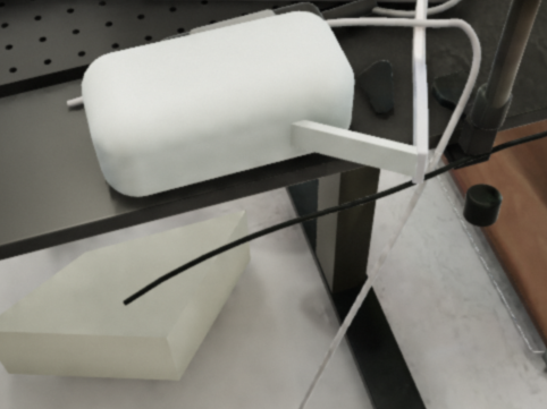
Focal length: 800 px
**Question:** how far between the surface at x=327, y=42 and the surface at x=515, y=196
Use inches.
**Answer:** 37.2

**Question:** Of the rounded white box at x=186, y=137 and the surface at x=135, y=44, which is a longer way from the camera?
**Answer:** surface at x=135, y=44

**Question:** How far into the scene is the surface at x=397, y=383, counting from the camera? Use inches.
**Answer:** 47.1

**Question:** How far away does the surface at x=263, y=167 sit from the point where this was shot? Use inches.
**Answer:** 21.4

